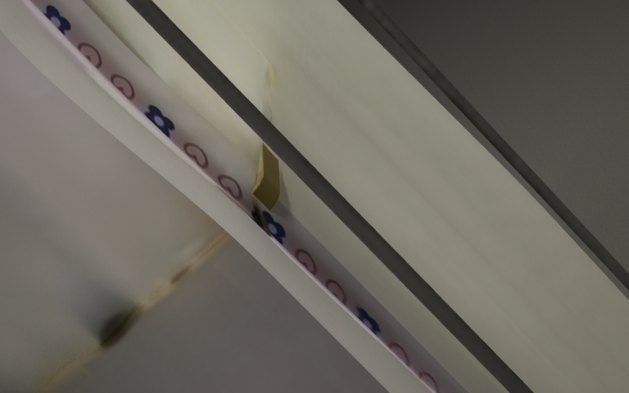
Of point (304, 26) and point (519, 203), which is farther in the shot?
point (519, 203)

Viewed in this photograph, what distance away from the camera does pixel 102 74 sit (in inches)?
83.16

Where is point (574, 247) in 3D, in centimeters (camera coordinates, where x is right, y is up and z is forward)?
(33.3, -6.5, 296.4)

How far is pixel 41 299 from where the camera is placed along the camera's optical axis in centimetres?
220.3

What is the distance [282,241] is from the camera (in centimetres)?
218.3

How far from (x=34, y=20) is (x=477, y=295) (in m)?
0.677

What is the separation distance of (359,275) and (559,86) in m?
1.834

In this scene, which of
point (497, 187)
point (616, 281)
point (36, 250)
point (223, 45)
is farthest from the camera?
point (616, 281)

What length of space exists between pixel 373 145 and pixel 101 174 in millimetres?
544

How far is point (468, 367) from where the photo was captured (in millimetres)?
2323

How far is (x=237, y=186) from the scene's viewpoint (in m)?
2.173

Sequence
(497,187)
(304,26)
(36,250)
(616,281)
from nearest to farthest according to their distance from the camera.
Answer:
(36,250), (304,26), (497,187), (616,281)

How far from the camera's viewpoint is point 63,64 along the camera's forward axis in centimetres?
207.3

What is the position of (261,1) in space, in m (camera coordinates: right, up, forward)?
(-0.060, 0.221, 2.616)

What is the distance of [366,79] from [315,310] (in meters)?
0.708

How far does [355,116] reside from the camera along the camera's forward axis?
8.665 feet

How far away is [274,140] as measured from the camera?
199.0 cm

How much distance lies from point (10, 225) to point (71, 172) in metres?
0.081

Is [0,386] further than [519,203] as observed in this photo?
No

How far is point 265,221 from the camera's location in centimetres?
217.9

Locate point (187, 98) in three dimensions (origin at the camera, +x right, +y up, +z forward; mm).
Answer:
(-121, 93, 2210)

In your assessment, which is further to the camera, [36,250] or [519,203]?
[519,203]

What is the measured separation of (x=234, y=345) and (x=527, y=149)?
5.799 feet
